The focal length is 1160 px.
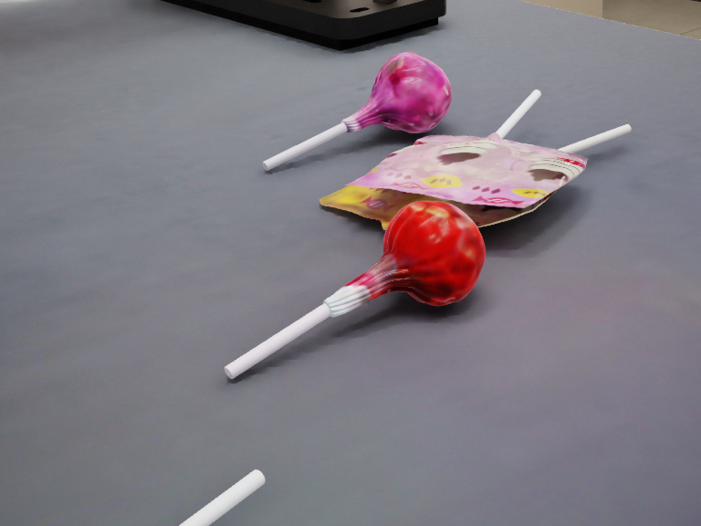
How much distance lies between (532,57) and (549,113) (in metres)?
0.08

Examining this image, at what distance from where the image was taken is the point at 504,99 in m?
0.47

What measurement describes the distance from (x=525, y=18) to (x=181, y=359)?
1.141ft

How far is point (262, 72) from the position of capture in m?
0.52

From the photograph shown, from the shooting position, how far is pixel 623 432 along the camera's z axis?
0.26 metres

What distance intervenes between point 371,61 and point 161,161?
140 mm

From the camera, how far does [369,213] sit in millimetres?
362

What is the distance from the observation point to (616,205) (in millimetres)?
366

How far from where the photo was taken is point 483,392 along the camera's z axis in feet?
0.89

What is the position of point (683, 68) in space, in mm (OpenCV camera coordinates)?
(141, -82, 491)

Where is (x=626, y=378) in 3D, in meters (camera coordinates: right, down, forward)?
(0.065, 0.027, 0.274)

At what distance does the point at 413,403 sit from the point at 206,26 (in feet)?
1.24

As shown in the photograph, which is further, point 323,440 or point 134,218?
point 134,218

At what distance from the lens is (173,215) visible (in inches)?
14.87

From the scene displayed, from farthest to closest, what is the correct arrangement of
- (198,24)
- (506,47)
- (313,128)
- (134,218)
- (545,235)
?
(198,24) > (506,47) > (313,128) > (134,218) > (545,235)

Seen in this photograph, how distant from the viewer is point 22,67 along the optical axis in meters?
0.55

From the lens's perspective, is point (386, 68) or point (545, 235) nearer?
point (545, 235)
